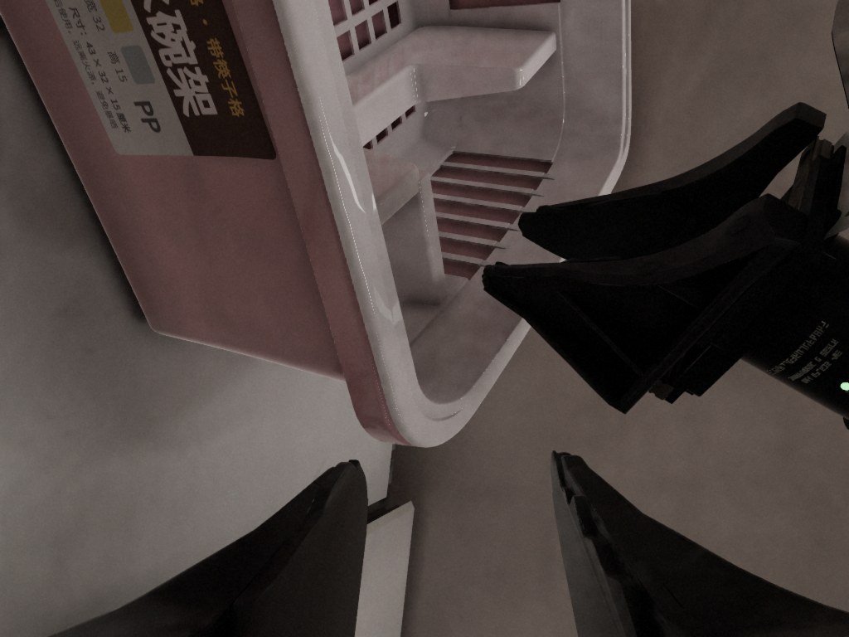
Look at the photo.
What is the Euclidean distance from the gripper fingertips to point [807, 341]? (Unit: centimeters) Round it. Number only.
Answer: 17
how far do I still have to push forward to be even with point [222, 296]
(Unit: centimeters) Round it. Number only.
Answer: 13
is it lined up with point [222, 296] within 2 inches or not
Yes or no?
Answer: No
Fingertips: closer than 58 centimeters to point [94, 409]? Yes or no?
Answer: Yes
